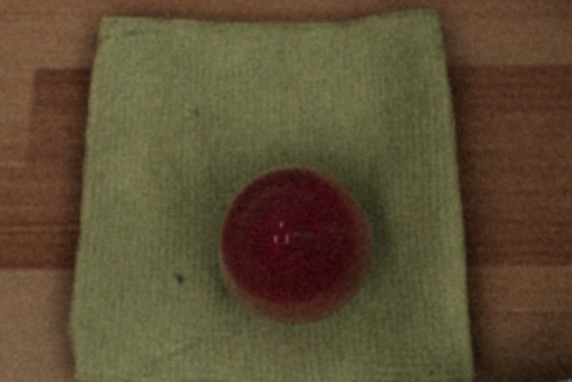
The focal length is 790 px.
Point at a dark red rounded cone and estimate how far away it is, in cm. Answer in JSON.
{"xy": [309, 275], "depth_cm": 18.2}
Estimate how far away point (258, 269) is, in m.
0.180
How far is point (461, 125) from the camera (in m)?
0.236
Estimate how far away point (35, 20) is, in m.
0.245
